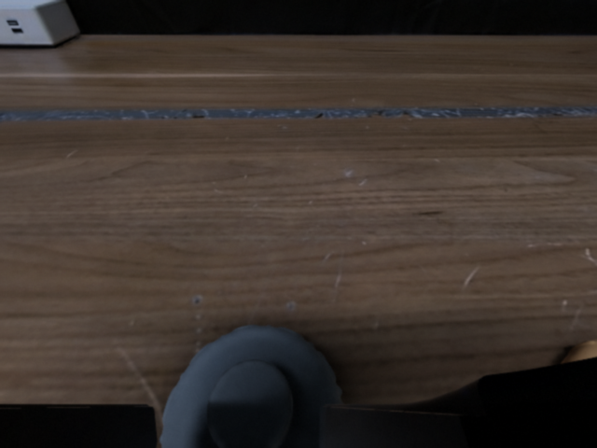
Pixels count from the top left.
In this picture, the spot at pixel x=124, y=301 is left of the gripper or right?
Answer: Left.
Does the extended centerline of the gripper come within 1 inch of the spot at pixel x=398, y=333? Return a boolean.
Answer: False
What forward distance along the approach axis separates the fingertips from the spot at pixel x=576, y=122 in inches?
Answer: About 8 inches.
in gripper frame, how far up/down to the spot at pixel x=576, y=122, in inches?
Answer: Up 4 inches.
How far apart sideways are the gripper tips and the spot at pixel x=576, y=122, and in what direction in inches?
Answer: Right 11 inches.
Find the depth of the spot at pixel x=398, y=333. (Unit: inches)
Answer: About 5 inches.
